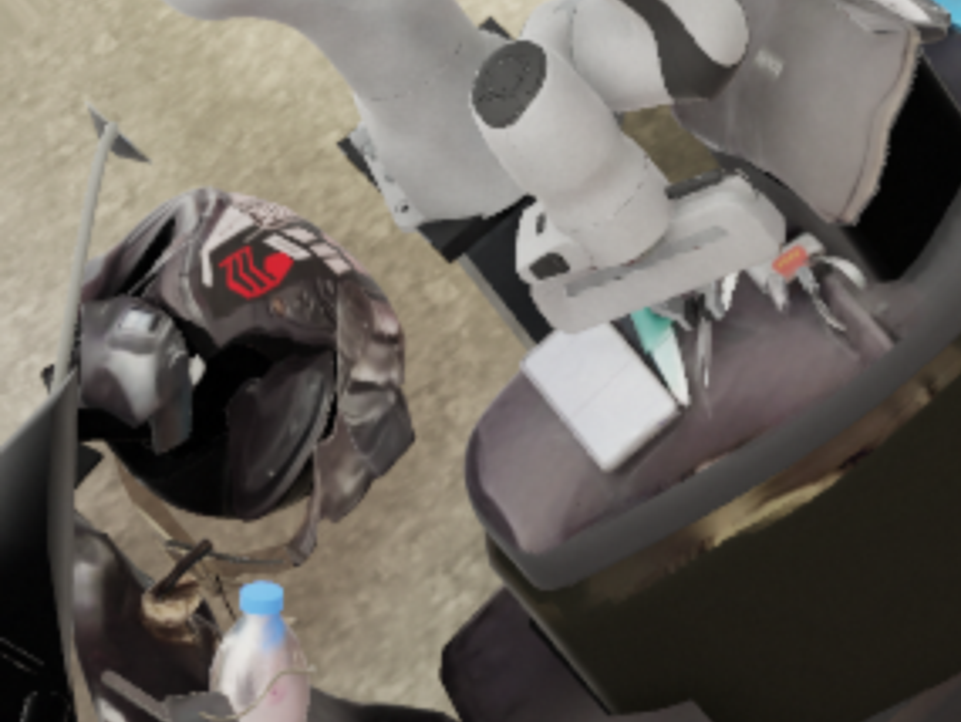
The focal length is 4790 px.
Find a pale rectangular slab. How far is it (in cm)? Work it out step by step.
Position in the image: (612, 426)
Edge pixels: (562, 418), (638, 357)
Span in the image = √((638 − 562)² + (418 − 357)²) = 97 px
Physical span ≈ 7.5 cm
Depth = focal length × physical span ÷ span in the image = 4790 × 7.5 ÷ 97 = 370.4 cm
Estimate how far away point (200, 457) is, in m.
3.76
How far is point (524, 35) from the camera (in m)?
3.61
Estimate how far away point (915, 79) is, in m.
3.64
